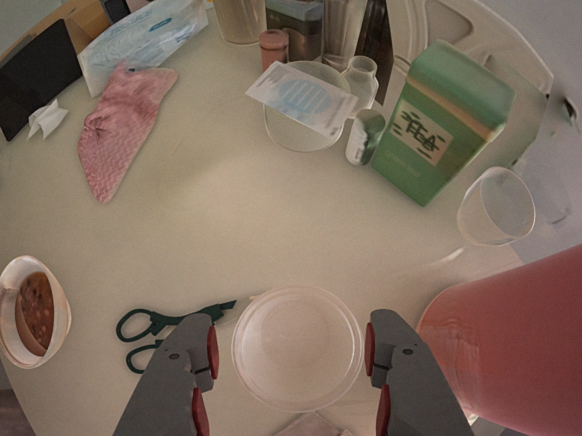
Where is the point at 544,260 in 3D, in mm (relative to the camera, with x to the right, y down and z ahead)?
(193, 32, 159)

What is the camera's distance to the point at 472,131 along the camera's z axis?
0.705 ft

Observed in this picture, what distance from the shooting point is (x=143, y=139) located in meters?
0.399

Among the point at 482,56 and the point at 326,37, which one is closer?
the point at 482,56

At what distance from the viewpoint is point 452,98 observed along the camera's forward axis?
20.7 cm

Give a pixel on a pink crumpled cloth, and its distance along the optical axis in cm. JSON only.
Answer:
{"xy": [141, 97], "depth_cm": 41.9}

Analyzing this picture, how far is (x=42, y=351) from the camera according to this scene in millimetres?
254

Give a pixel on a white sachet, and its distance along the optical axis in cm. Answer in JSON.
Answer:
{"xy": [299, 104], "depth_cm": 32.4}

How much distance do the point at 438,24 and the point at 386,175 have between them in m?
0.233

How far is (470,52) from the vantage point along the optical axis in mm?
294

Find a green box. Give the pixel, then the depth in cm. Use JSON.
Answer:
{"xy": [419, 125], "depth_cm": 26.1}

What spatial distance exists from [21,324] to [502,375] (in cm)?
54.1

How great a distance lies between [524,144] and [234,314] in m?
0.459

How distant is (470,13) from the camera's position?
0.825ft

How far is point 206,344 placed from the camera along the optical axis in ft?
0.503

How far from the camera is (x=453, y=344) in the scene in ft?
0.702

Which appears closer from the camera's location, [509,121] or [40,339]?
[40,339]

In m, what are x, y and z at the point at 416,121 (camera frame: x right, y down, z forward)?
(0.125, -0.096, 0.260)

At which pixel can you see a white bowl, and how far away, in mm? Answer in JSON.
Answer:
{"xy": [39, 304], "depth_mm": 275}

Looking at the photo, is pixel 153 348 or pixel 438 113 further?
pixel 153 348

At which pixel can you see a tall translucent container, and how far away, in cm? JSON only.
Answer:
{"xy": [314, 339], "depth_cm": 30.0}

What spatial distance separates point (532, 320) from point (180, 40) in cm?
61.6
